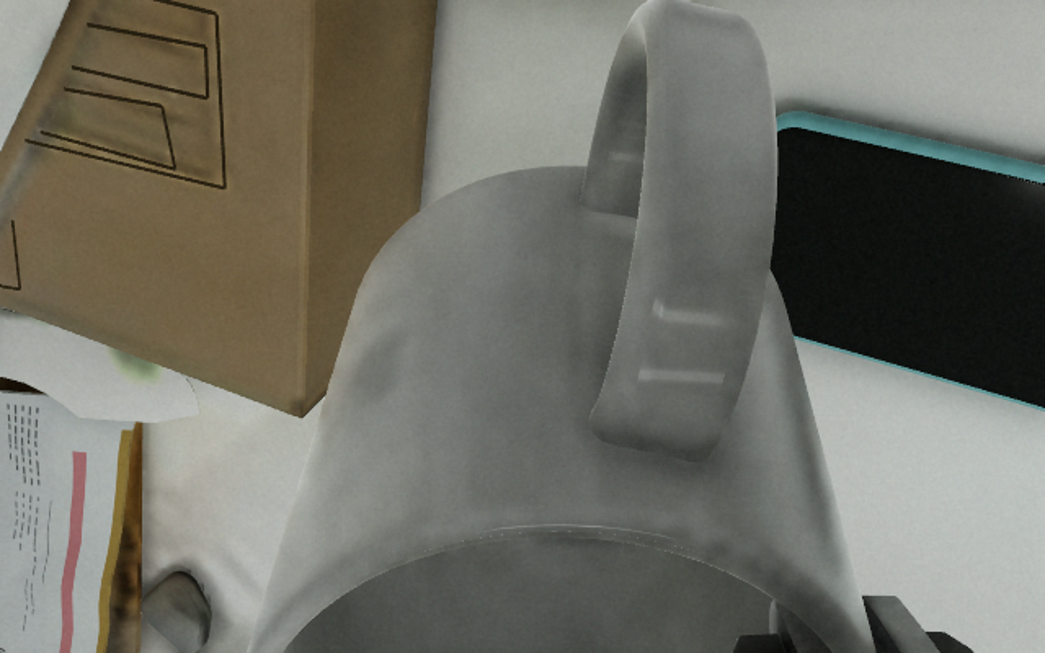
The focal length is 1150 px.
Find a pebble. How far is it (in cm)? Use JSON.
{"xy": [182, 626], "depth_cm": 56.3}
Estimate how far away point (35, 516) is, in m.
0.517
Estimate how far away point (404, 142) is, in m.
0.374
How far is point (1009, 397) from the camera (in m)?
0.347
